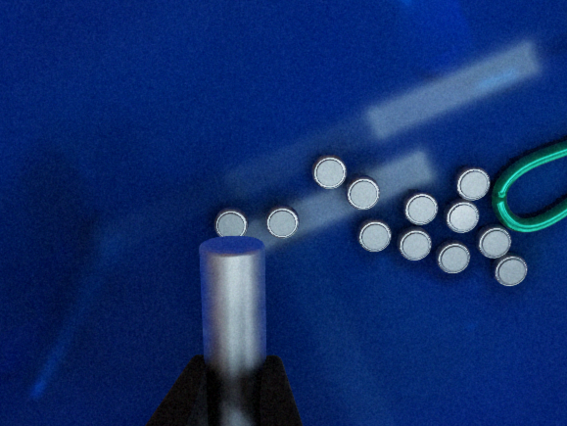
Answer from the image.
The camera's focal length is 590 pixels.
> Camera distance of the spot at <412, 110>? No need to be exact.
16 cm
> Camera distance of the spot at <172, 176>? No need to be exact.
16 cm
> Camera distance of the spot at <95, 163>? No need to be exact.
16 cm
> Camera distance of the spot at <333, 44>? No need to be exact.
16 cm
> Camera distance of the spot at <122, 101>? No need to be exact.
16 cm
